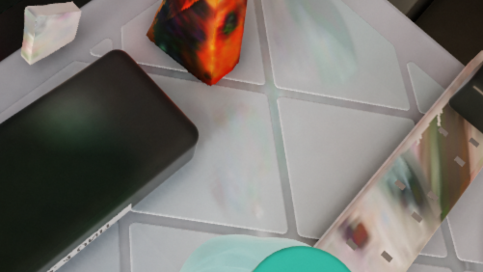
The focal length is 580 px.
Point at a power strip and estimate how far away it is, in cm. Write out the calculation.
Position in the image: (389, 200)
Edges: (392, 153), (456, 202)
Size in the image = sqrt((456 - 392)^2 + (202 - 153)^2) = 81 px
Physical size: about 5.3 cm
Distance = focal length * physical size / size in the image = 580 * 5.3 / 81 = 38.0 cm
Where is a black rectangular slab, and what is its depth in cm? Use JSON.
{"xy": [36, 193], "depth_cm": 32.8}
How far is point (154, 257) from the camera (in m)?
0.368
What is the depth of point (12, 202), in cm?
32.4
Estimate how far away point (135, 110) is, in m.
0.359
